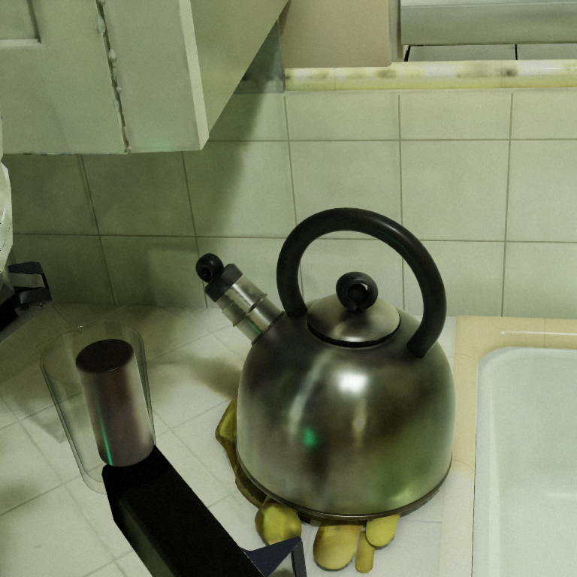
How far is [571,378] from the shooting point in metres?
0.968

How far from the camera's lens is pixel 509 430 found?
98.1 cm

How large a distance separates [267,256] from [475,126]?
25.9 cm

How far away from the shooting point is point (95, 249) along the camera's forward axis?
1.028 metres

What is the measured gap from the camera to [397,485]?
740 millimetres

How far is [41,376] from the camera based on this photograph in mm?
965

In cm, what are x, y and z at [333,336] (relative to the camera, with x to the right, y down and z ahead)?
(3.6, 3.7, 73.4)

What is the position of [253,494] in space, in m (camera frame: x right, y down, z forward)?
(-0.030, 0.176, 0.799)

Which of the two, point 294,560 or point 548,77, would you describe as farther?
point 548,77

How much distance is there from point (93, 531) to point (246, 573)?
23.14 inches

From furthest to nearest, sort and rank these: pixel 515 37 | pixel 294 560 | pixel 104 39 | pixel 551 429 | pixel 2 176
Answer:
pixel 551 429, pixel 515 37, pixel 294 560, pixel 104 39, pixel 2 176

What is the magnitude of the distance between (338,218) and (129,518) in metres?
0.479

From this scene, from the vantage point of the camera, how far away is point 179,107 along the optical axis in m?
0.562

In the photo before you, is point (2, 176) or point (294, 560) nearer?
point (2, 176)

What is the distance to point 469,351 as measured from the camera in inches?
37.21

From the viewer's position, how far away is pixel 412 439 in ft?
2.389

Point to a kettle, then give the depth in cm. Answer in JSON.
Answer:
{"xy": [341, 418], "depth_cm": 71.2}

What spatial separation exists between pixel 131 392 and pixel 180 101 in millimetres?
338
